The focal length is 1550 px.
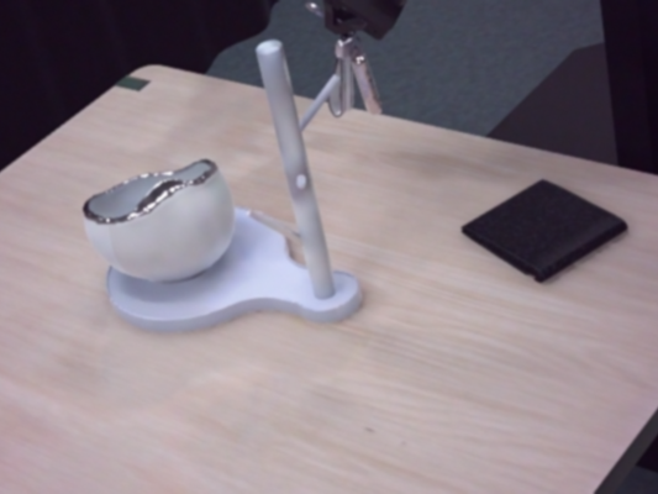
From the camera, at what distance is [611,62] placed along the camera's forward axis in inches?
74.42

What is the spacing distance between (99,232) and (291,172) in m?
0.200

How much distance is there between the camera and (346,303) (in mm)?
1327

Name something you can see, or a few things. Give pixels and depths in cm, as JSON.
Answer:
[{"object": "black wallet", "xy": [552, 229], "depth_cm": 135.4}, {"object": "pale blue-grey stand", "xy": [288, 283], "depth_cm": 136.9}, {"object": "white bowl", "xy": [137, 211], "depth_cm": 133.3}, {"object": "key fob keychain", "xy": [345, 47], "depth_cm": 141.3}]

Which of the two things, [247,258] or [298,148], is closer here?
[298,148]

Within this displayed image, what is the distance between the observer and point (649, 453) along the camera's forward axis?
1856 mm

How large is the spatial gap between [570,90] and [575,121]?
0.271 ft

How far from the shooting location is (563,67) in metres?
2.259

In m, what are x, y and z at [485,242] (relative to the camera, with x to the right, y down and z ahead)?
(0.138, -0.004, 1.365)

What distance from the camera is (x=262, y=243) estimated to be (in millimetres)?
1425

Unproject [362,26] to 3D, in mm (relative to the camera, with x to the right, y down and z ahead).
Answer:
(29, -193, 1357)

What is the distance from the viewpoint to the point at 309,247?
1.307m

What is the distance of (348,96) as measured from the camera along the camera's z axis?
57.45 inches

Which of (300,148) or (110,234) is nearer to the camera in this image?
(300,148)

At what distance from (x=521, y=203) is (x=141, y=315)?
0.356 meters

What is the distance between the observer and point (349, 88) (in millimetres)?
1454

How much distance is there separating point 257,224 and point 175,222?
0.134 m

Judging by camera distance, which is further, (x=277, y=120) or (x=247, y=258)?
(x=247, y=258)
